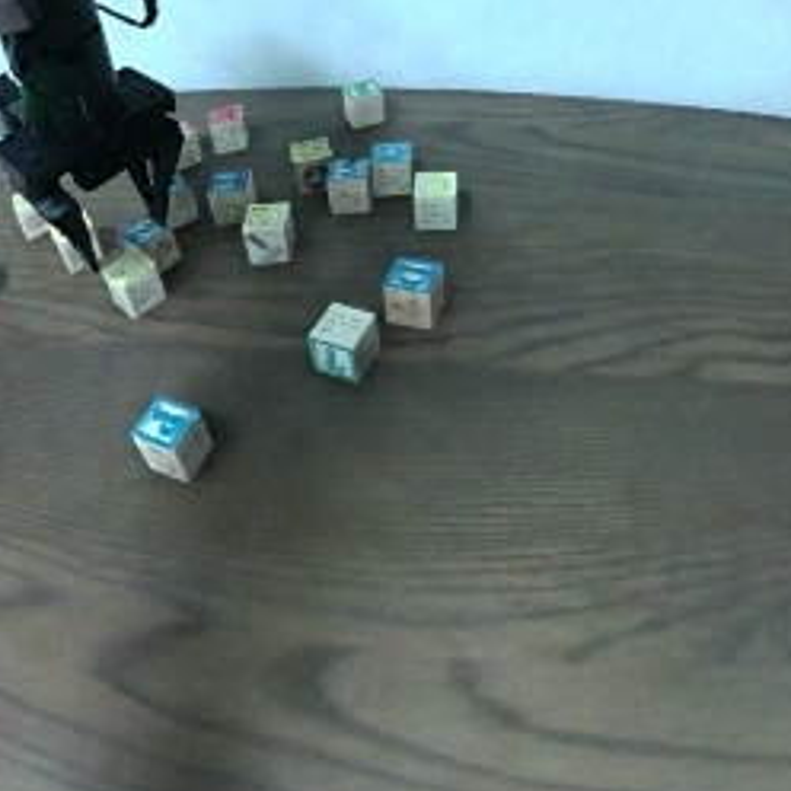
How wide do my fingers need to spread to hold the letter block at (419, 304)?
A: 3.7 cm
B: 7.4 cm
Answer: A
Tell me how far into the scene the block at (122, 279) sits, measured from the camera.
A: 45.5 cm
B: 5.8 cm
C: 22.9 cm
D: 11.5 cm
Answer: A
